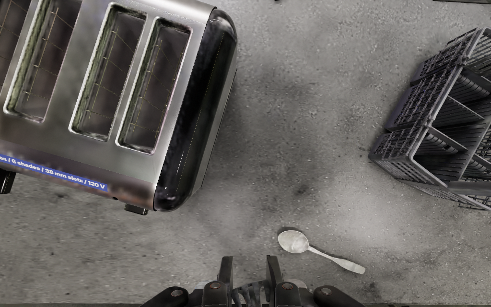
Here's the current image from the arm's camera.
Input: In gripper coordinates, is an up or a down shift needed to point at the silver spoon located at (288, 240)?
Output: Shift down.
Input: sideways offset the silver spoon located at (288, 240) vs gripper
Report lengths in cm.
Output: My estimate is 7.3 cm to the right.
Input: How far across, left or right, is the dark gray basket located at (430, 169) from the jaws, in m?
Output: Something like 0.288 m to the right.
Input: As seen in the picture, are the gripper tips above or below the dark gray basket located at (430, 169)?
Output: In the picture, the gripper tips are below the dark gray basket located at (430, 169).
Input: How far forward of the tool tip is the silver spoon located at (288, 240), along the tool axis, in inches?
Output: Approximately 10.6 in.
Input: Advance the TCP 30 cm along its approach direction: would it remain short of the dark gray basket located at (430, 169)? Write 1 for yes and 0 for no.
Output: 0
